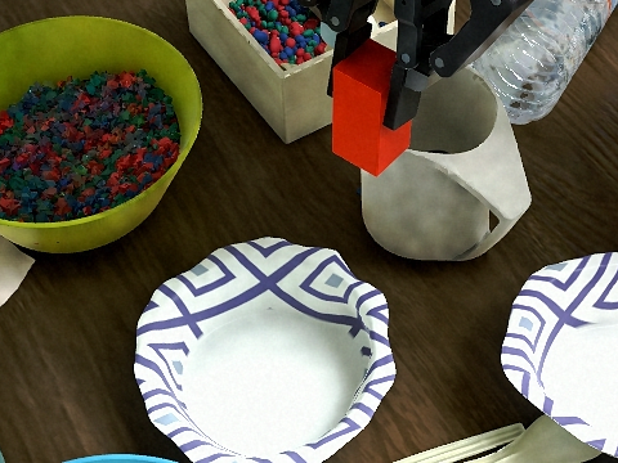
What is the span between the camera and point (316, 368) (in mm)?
797

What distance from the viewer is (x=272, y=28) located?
3.169ft

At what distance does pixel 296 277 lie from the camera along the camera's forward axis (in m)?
0.81

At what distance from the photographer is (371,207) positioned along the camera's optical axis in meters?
0.83

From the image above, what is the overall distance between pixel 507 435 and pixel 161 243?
0.25m

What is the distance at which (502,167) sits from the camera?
77.5 centimetres

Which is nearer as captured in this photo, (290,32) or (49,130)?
(49,130)

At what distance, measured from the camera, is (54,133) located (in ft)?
2.92

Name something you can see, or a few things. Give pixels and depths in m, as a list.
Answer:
- white patterned bowl [264, 394]: 0.788 m
- plastic spoon [507, 435]: 0.762 m
- wooden box [276, 85]: 0.877 m
- red block [355, 118]: 0.693 m

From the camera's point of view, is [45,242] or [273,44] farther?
[273,44]

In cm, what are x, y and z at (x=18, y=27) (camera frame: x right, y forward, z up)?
(-18.7, 89.3, 13.1)

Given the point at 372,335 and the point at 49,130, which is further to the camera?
the point at 49,130

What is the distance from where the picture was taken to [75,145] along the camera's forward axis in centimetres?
87.9

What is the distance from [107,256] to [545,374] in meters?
0.28

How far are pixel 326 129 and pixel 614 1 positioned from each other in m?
0.21

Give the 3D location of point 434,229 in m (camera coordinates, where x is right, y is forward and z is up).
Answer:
(0.073, 0.813, 0.001)

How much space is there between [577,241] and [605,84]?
0.14m

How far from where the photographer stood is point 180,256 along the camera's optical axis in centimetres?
85.5
